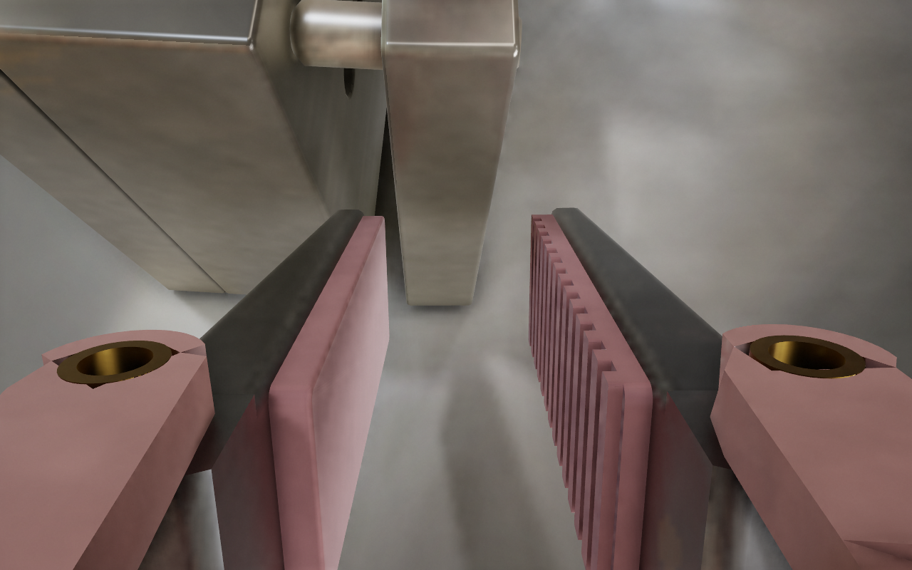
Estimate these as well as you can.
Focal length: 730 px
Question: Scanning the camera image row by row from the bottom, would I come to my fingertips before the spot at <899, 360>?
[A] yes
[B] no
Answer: B

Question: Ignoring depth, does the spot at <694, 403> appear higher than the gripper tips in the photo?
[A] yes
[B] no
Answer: B

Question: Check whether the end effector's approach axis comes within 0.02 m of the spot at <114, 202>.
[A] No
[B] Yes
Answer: A

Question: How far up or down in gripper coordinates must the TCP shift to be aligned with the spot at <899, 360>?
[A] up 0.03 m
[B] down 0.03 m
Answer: B

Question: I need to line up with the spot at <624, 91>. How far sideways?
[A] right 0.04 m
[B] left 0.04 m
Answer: A

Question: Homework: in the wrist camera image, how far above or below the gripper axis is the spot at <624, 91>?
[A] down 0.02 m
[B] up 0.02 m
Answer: B

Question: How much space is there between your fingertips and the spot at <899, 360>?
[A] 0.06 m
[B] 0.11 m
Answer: B

